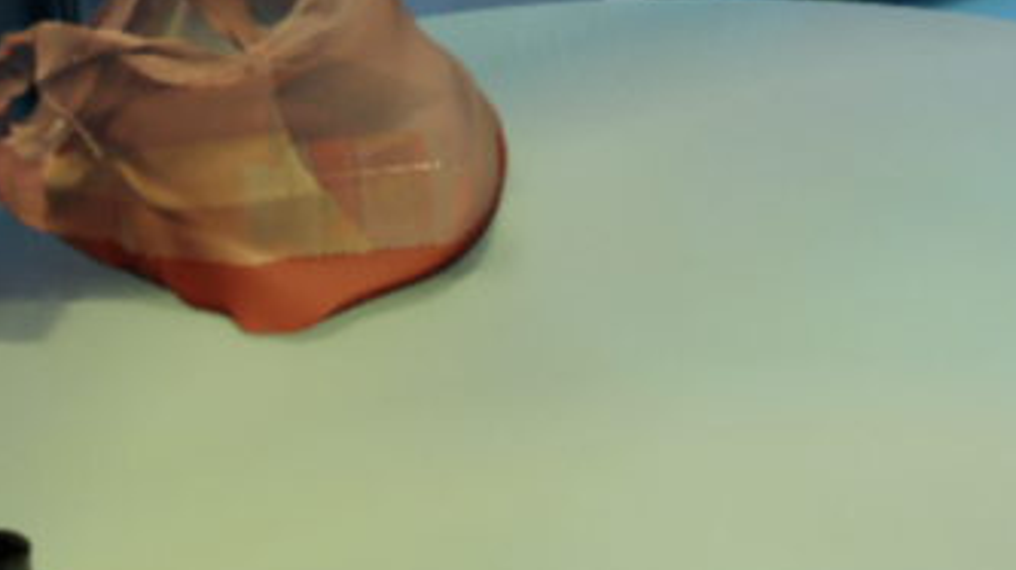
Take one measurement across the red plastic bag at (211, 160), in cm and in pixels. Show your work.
Physical size ≈ 19.4 cm
Edges: (77, 249), (417, 25)
Size in pixels = √((417 − 77)² + (249 − 25)²) = 407 px
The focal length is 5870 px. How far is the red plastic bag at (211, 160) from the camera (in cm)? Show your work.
Distance from the camera = focal length × physical size / size in pixels = 5870 × 19.4 / 407 = 279.8 cm
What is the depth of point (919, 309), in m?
2.737
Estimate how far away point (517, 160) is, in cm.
288.7
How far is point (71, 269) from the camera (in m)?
2.802
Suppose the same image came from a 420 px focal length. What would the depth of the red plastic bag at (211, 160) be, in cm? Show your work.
Distance from the camera = focal length × physical size / size in pixels = 420 × 19.4 / 407 = 20.0 cm
